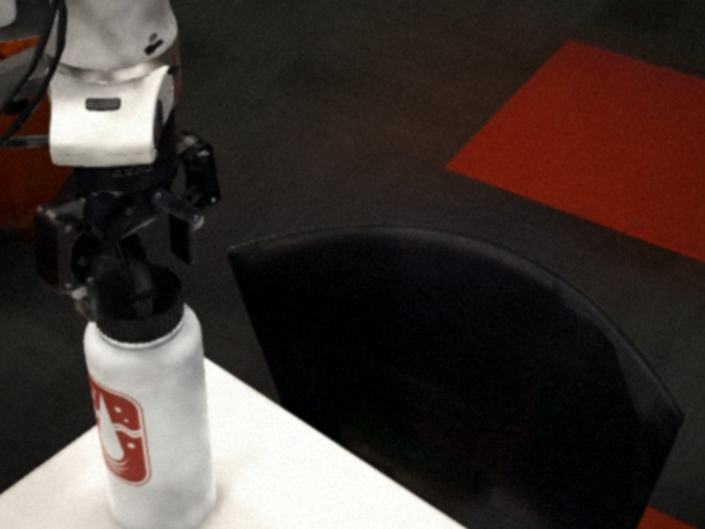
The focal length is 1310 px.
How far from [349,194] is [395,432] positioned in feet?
4.08

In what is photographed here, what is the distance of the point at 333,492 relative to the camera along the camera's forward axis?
1.14 m

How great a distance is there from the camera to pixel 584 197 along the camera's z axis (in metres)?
2.65

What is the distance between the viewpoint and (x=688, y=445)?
2.14 metres

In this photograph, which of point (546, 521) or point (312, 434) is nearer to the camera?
point (312, 434)

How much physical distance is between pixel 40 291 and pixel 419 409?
1.21 metres

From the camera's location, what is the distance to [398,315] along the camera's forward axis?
1.35m

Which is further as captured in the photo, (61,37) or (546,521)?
(546,521)

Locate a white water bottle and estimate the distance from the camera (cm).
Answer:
(137, 451), 102.8 cm

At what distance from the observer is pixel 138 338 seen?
966 millimetres

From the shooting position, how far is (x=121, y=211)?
35.44 inches

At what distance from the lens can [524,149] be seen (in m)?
2.78

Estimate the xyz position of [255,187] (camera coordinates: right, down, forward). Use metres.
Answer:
(-0.199, -0.158, 2.675)

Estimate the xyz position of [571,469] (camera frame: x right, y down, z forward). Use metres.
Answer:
(0.223, 0.208, 1.333)

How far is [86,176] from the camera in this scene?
87.2 centimetres

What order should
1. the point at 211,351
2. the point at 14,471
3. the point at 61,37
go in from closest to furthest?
the point at 61,37 → the point at 14,471 → the point at 211,351

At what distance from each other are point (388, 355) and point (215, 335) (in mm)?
991

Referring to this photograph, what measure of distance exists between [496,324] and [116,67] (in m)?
0.61
